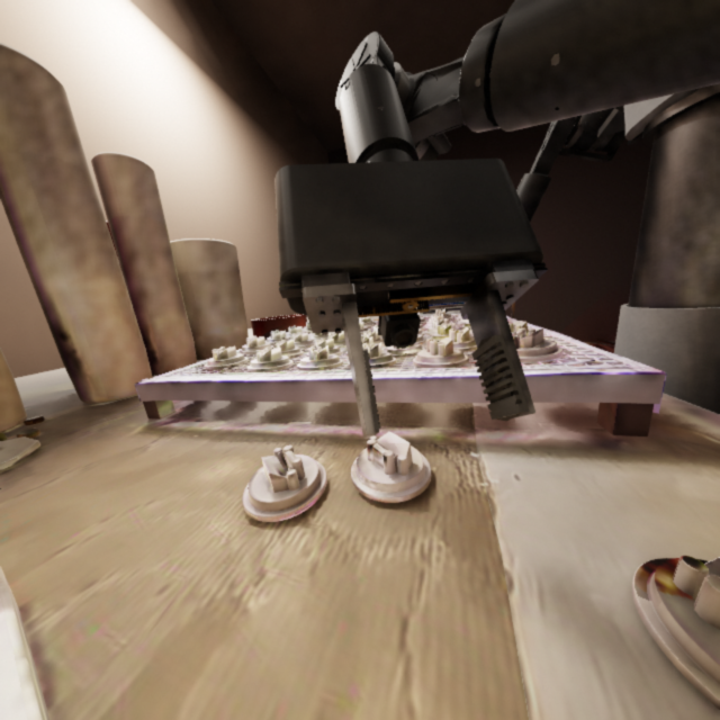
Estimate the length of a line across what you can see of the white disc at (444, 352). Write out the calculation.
True size ≈ 5.4 cm
Edges: (418, 352), (463, 352)
Size in the image = 463 - 418 = 45 px
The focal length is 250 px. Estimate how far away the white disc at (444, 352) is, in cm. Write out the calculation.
Distance = focal length × true size / size in the image = 250 × 5.4 / 45 = 30.0 cm
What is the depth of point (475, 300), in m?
0.14
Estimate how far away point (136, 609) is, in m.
0.13
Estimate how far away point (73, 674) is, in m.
0.11
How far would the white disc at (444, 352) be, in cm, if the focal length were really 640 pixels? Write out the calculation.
Distance = focal length × true size / size in the image = 640 × 5.4 / 45 = 76.8 cm
